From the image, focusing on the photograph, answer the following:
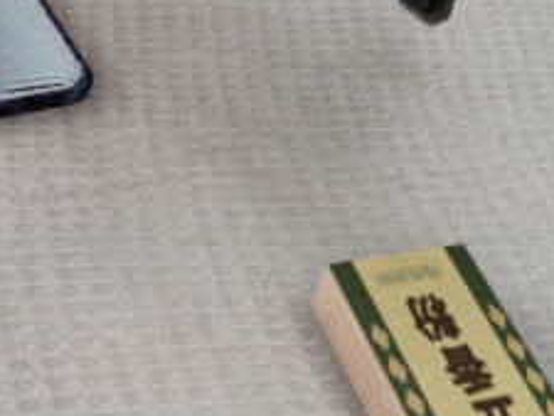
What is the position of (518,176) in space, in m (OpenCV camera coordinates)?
(0.104, -0.014, 0.546)

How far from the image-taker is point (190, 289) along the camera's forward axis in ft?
1.497

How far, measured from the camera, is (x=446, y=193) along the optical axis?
0.527 meters

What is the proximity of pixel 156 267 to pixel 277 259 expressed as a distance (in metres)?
0.047

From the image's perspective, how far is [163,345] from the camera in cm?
43.5

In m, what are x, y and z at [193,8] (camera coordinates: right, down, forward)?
(-0.038, -0.091, 0.576)

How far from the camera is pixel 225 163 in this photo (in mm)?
508

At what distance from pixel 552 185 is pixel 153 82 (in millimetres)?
177

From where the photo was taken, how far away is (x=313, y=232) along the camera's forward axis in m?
0.492

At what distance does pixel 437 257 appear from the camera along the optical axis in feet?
1.525

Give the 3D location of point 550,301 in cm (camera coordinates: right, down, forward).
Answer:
(10.7, 3.7, 49.6)

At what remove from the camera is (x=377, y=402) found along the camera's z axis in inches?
16.80

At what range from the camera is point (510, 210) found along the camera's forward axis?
1.735ft

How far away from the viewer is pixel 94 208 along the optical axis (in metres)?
0.473

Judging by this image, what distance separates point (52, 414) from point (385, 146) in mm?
202
